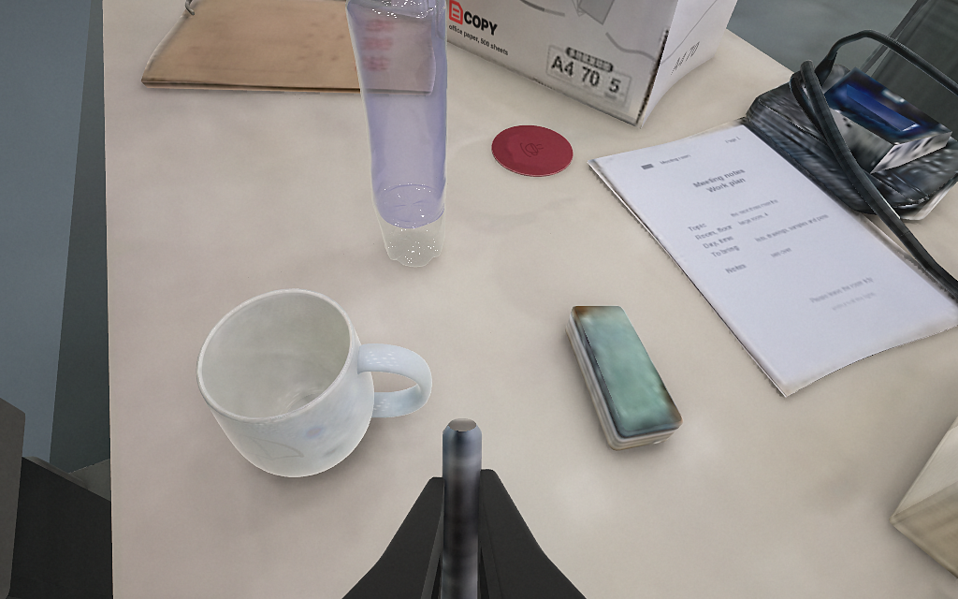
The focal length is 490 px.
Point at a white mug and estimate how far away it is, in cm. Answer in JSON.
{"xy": [270, 354], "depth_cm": 32.7}
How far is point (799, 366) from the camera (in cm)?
38.9
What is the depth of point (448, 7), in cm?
64.9
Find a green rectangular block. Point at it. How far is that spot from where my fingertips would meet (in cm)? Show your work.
Where the fingertips would meet: at (461, 496), depth ≈ 11.0 cm
Green rectangular block: at (650, 411), depth ≈ 32.6 cm
Ahead = object depth − fingertip depth = 32.6 − 11.0 = 21.6 cm
Right of the fingertips ≈ 11.8 cm
Down from the fingertips ≈ 3.0 cm
Distance = √(ahead² + right² + down²) = √(21.6² + 11.8² + 3.0²) = 24.8 cm
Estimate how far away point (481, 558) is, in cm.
9.5
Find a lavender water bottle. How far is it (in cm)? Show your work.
Location: (404, 159)
Edge pixels: (366, 133), (448, 132)
Span in pixels = √((448 − 366)² + (133 − 132)²) = 82 px
True span ≈ 5.6 cm
Distance from the camera = focal length × true span ÷ span in pixels = 490 × 5.6 ÷ 82 = 33.5 cm
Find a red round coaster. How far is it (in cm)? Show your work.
Location: (522, 146)
Edge pixels: (492, 151), (572, 151)
Span in pixels = 572 − 492 = 80 px
True span ≈ 8.9 cm
Distance from the camera = focal length × true span ÷ span in pixels = 490 × 8.9 ÷ 80 = 54.5 cm
